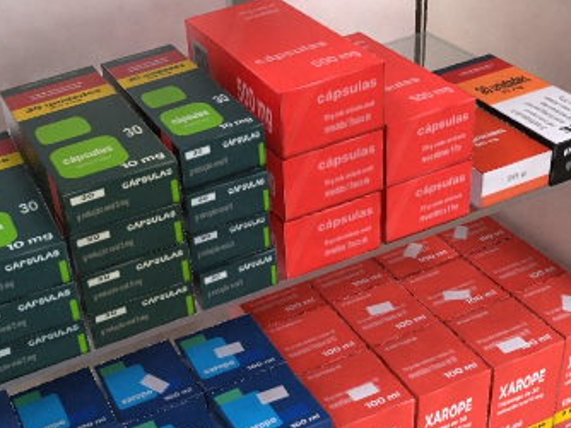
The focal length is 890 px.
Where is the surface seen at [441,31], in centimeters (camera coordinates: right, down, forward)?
(13.1, -15.6, 79.4)

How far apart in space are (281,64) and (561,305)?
13.37 inches

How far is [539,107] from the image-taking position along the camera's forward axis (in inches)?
23.89

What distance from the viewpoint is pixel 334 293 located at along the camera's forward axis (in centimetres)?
72.1

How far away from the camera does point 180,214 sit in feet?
1.48

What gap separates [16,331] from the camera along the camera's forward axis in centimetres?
43.5

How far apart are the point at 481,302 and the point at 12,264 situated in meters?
0.41

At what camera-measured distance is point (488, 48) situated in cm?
74.8

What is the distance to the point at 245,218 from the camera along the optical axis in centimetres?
47.6

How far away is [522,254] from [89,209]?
0.44 meters

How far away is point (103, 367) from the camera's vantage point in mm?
640

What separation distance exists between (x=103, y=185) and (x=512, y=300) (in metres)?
0.39

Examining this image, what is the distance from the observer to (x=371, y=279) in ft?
2.41

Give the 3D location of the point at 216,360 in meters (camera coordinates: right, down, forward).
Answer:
(-0.051, 0.106, 0.644)
